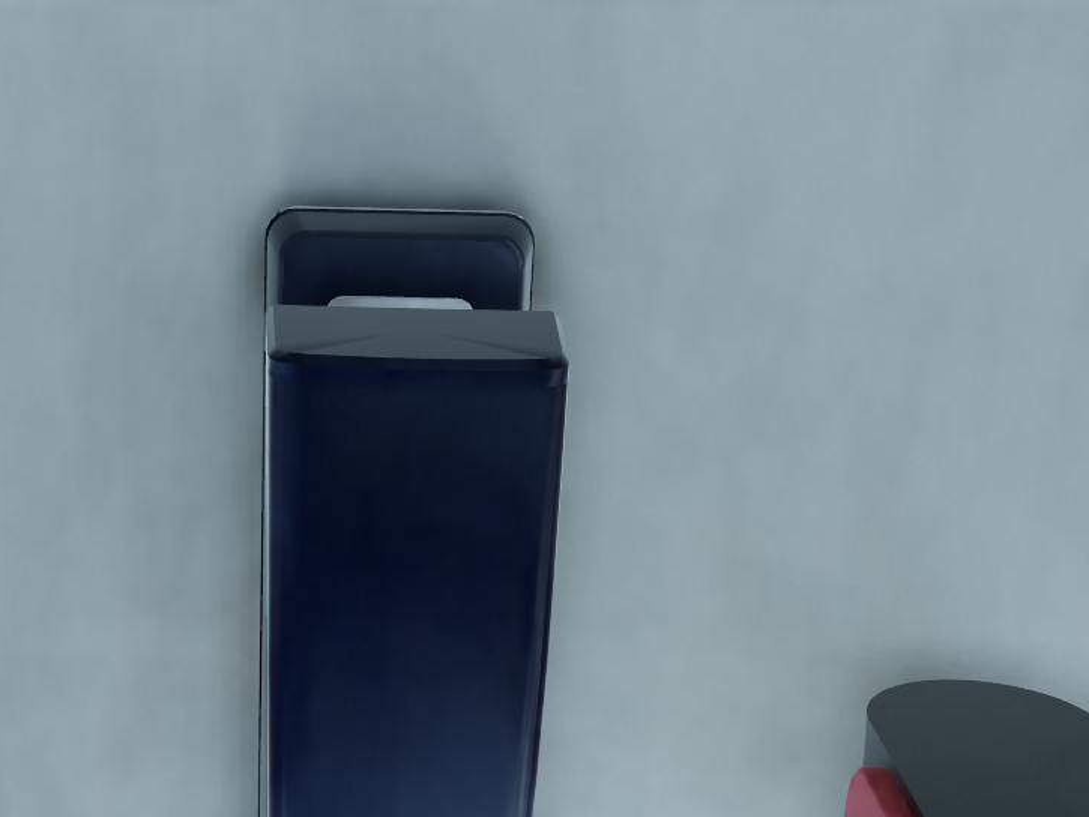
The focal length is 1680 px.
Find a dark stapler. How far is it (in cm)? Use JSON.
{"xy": [409, 611], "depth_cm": 15.4}
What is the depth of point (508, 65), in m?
0.20
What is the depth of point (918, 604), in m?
0.21
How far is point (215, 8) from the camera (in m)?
0.19
